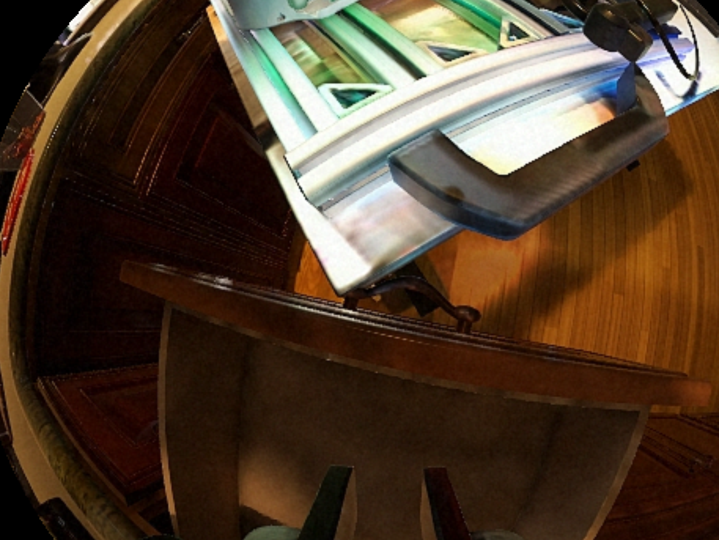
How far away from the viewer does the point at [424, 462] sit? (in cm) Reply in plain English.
About 22.5 cm from the camera.
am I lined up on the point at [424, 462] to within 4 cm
No.
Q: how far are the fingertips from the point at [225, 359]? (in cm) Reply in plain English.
Estimated at 21.1 cm.
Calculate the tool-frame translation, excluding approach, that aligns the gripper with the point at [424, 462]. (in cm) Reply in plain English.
The gripper should go 2.9 cm right and 8.5 cm down.
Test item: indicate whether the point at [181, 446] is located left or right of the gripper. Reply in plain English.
Left, I think.
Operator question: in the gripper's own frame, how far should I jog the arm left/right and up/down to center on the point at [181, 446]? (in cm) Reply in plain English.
The alignment correction needed for the point at [181, 446] in the gripper frame is 16.8 cm left and 6.1 cm down.
